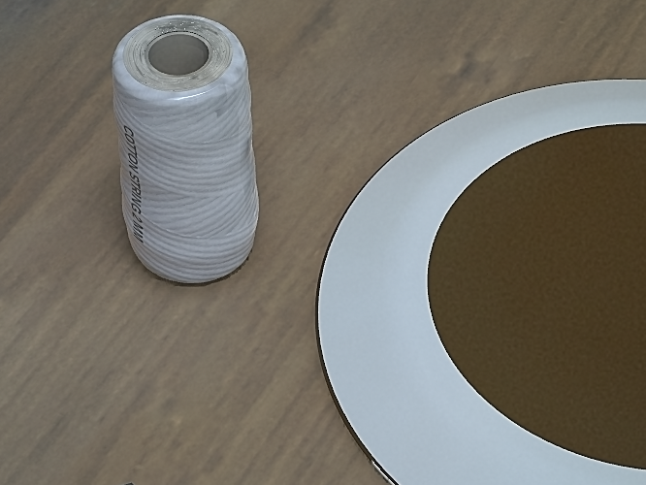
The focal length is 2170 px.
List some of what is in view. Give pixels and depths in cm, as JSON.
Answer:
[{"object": "white thread spool", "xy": [194, 112], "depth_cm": 77.4}]

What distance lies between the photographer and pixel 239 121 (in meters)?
0.791

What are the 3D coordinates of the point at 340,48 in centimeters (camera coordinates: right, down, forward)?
(0.8, -8.4, 93.5)

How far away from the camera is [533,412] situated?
0.778 m

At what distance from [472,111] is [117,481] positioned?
23.1cm

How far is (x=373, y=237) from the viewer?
2.771 ft

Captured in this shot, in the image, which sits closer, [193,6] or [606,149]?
[606,149]

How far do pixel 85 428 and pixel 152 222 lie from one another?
3.21 inches

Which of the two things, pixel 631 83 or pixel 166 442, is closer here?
pixel 166 442

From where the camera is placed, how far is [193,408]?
2.635ft

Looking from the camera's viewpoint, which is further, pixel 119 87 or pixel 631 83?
pixel 631 83

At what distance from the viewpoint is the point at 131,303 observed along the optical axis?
838 mm

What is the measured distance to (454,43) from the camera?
3.075ft

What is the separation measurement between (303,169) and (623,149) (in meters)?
0.130

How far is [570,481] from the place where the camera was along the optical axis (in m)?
0.757

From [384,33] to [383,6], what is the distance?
0.018m

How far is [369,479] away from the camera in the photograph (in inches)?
30.72

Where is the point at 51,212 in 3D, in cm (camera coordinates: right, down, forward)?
(-10.9, -1.2, 87.1)
